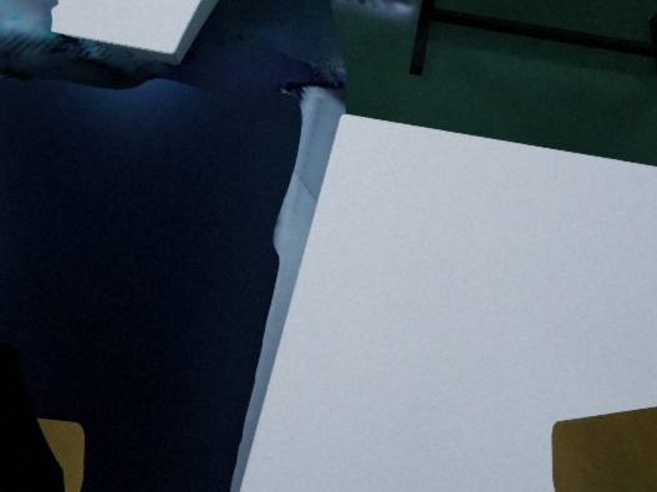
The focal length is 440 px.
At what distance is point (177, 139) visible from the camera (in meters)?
0.481

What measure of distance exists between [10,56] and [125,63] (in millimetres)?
119

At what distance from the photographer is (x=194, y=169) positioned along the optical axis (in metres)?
0.463

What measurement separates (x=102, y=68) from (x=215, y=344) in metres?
0.364

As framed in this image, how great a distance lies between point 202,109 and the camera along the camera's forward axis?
20.17 inches

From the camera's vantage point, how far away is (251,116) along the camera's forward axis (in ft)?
1.628

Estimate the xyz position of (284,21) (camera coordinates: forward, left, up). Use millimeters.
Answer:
(643, 61, 316)

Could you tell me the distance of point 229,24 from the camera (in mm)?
603

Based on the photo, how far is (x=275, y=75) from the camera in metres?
0.584

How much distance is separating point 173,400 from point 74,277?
0.482 ft

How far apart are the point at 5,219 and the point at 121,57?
0.738 feet

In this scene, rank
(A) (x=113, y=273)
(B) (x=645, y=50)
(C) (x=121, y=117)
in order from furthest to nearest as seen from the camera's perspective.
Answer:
(B) (x=645, y=50) > (C) (x=121, y=117) > (A) (x=113, y=273)

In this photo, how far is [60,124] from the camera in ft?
1.538

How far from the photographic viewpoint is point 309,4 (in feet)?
2.263

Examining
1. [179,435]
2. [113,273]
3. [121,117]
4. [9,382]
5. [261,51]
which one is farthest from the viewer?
[261,51]

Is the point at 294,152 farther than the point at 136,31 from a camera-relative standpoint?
No

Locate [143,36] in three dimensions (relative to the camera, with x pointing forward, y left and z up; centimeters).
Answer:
(54.0, 21.3, 24.3)

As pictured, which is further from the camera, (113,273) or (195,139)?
(195,139)

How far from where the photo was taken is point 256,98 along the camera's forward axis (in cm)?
51.1

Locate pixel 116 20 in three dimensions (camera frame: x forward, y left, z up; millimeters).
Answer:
(552, 249, 266)

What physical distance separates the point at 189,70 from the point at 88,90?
111 mm

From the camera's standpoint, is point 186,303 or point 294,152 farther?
point 294,152

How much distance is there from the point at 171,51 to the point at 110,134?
0.132 m
